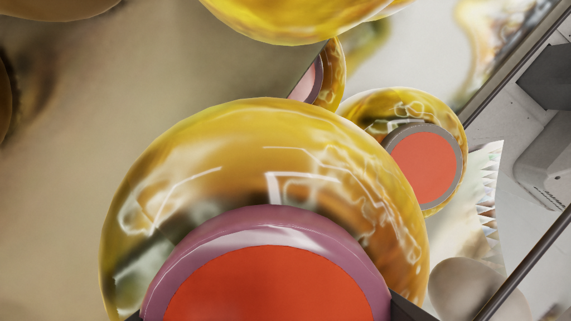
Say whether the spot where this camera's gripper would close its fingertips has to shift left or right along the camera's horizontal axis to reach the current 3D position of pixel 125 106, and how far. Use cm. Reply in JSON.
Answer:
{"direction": "left", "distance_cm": 10.5}

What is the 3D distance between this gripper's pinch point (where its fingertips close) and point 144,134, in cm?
16.8

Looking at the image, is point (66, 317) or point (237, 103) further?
point (66, 317)

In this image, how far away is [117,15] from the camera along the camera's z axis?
0.693 ft

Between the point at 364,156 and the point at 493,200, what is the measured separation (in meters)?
0.246

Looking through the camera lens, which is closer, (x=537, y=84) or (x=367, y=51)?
(x=367, y=51)

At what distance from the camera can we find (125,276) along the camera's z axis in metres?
0.103

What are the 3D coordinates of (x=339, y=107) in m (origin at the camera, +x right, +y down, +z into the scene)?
(0.057, -0.056, 0.342)

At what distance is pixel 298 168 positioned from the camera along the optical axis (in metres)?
0.099

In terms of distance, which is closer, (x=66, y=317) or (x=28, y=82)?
(x=28, y=82)

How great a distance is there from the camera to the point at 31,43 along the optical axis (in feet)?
0.694

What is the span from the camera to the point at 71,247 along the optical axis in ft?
0.796

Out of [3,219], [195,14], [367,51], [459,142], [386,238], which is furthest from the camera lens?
[367,51]

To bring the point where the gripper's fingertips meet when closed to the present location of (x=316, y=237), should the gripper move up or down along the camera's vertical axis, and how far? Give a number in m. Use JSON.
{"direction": "up", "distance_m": 0.028}

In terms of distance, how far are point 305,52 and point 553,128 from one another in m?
0.920

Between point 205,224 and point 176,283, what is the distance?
1.7cm

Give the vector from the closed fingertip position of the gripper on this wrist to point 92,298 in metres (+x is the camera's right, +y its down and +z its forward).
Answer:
(-0.144, 0.059, 0.147)

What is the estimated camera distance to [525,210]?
1.188 m

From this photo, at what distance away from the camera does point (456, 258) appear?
255 millimetres

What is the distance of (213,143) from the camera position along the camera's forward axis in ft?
0.335

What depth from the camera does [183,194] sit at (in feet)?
0.322

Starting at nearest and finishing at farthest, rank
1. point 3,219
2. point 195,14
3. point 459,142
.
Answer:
1. point 195,14
2. point 3,219
3. point 459,142

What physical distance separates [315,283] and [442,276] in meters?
0.201

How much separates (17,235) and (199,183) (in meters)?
0.226

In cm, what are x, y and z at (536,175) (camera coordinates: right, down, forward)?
(62.4, 3.8, 80.9)

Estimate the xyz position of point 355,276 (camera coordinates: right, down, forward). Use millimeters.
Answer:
(19, 31, 88)

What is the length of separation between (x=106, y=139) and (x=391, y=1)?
0.654 ft
